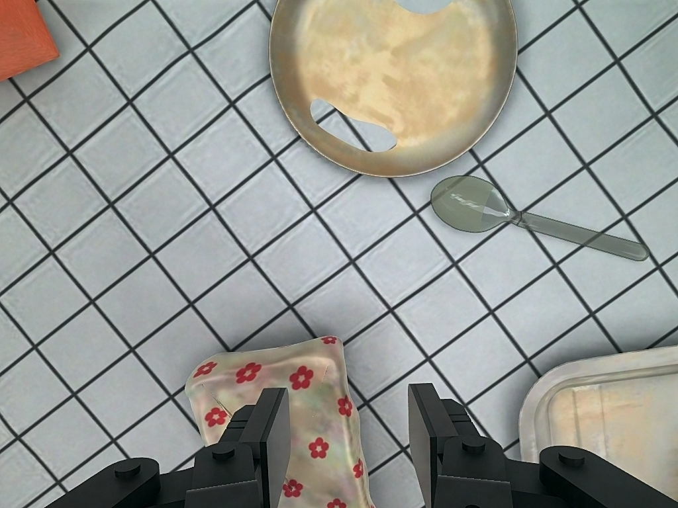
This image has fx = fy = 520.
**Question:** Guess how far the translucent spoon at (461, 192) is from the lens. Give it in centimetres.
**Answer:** 30.0 centimetres.

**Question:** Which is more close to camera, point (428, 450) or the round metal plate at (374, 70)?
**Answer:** Point (428, 450).

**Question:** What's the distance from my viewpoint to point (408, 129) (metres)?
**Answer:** The camera is 0.297 metres from point (408, 129).

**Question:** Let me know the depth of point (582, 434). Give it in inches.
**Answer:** It's 12.4 inches away.

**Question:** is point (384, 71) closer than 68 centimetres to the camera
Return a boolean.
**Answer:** True

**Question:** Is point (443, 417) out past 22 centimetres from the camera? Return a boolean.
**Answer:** False

